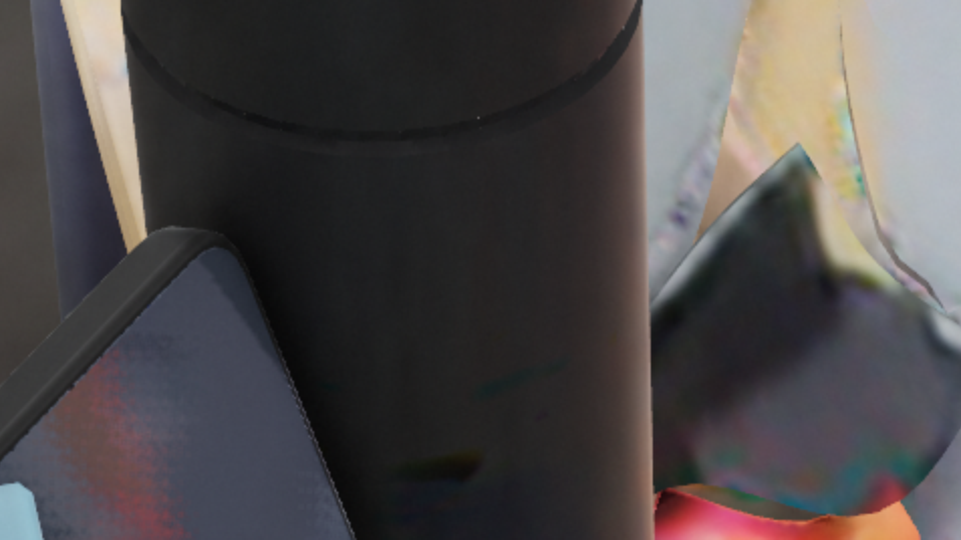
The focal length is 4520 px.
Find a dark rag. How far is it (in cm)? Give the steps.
Position in the image: (825, 393)
Edges: (674, 266), (902, 498)
Span in pixels = sqrt((902 - 674)**2 + (498 - 266)**2) = 325 px
Actual span ~ 5.4 cm
Distance from the camera = focal length * actual span / span in pixels = 4520 * 5.4 / 325 = 75.1 cm
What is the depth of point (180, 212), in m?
0.541
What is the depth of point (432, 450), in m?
0.549
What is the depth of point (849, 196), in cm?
80.2
